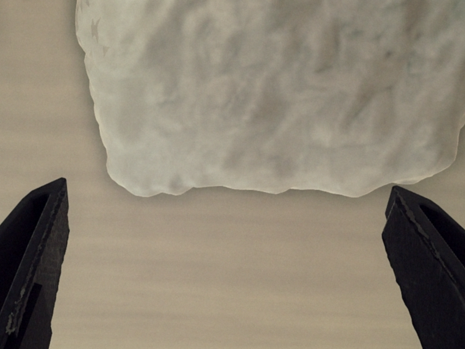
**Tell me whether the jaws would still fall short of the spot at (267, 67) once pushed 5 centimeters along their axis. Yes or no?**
No

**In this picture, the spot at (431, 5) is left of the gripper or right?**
That's right.

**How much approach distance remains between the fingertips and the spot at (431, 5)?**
2.8 centimeters ahead.

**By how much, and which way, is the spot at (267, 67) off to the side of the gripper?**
Something like 1.1 centimeters right.

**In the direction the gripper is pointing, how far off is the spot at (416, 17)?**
2.7 centimeters or so.

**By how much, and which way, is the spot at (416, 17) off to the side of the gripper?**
It's 4.5 centimeters right.

